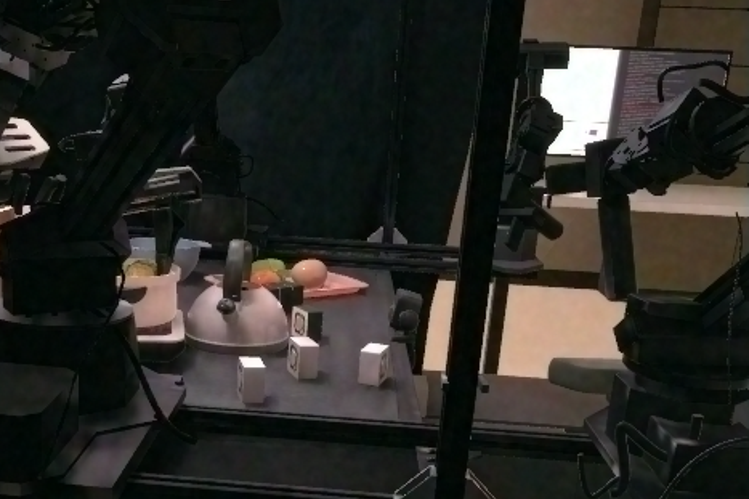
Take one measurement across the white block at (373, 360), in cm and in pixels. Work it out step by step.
Physical size ≈ 4.6 cm
Endpoints: (371, 386), (375, 343)
Apparent size = √((375 - 371)² + (386 - 343)²) = 43 px
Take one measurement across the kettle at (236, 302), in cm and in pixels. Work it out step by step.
Physical size ≈ 13.0 cm
Endpoints: (236, 241), (236, 356)
Apparent size = 356 - 241 = 115 px
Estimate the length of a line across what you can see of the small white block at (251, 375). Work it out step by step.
Physical size ≈ 4.4 cm
Endpoints: (251, 357), (251, 402)
Apparent size = 402 - 357 = 45 px
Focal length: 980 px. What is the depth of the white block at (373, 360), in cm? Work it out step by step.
Depth = focal length × physical size / apparent size = 980 × 4.6 / 43 = 104.8 cm
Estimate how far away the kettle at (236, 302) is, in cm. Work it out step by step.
Depth = focal length × physical size / apparent size = 980 × 13.0 / 115 = 110.8 cm
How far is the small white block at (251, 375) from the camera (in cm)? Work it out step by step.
Depth = focal length × physical size / apparent size = 980 × 4.4 / 45 = 95.8 cm
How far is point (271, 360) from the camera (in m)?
1.096
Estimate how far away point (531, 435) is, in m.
0.837
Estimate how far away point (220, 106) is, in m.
1.862
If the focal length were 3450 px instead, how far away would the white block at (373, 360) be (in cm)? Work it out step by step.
Depth = focal length × physical size / apparent size = 3450 × 4.6 / 43 = 369.1 cm
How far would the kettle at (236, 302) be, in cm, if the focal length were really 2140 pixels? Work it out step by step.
Depth = focal length × physical size / apparent size = 2140 × 13.0 / 115 = 241.9 cm
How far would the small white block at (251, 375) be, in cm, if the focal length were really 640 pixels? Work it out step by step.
Depth = focal length × physical size / apparent size = 640 × 4.4 / 45 = 62.6 cm
